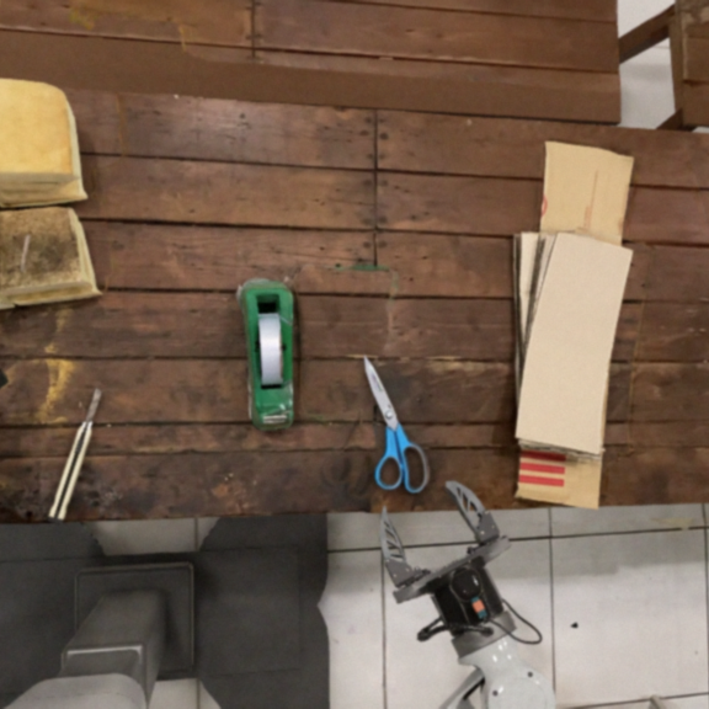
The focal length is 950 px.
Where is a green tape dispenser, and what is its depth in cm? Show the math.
Position in the image: (262, 300)
Edges: (262, 278), (279, 429)
Size in pixels = √((279 - 262)² + (429 - 278)²) = 152 px
Real size ≈ 22.4 cm
Depth = focal length × real size / size in pixels = 950 × 22.4 / 152 = 140.0 cm
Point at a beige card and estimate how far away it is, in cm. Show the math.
Position in the image: (580, 369)
Edges: (555, 445), (589, 239)
Size in pixels = √((589 - 555)² + (445 - 239)²) = 209 px
Real size ≈ 31.9 cm
Depth = focal length × real size / size in pixels = 950 × 31.9 / 209 = 145.0 cm
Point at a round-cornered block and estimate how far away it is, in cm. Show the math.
Position in the image: (41, 124)
Edges: (27, 81), (27, 181)
Size in pixels = 181 - 81 = 100 px
Real size ≈ 12.3 cm
Depth = focal length × real size / size in pixels = 950 × 12.3 / 100 = 116.8 cm
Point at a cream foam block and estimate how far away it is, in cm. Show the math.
Position in the image: (53, 257)
Edges: (33, 209), (43, 290)
Size in pixels = √((43 - 33)² + (290 - 209)²) = 82 px
Real size ≈ 10.4 cm
Depth = focal length × real size / size in pixels = 950 × 10.4 / 82 = 120.5 cm
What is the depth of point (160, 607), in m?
1.748
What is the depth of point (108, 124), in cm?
134.6
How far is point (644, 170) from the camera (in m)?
1.538
